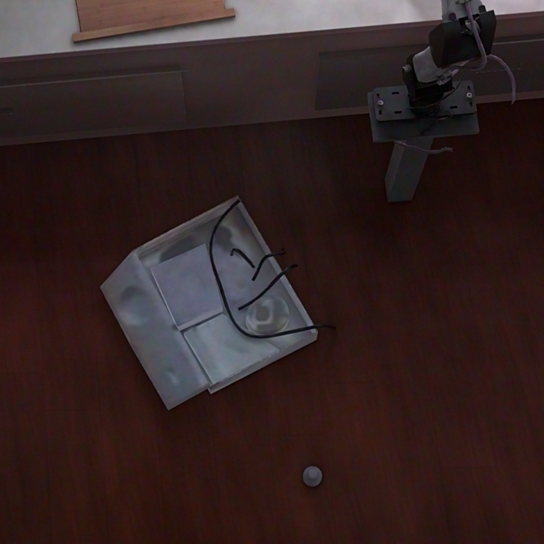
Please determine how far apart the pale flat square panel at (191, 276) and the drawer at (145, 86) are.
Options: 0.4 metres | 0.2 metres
0.4 metres

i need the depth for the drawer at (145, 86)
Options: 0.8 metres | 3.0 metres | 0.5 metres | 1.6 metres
3.0 metres

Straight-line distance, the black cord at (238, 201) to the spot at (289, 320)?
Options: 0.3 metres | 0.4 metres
0.3 metres

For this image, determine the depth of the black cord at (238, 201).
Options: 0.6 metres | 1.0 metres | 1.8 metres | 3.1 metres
3.1 metres

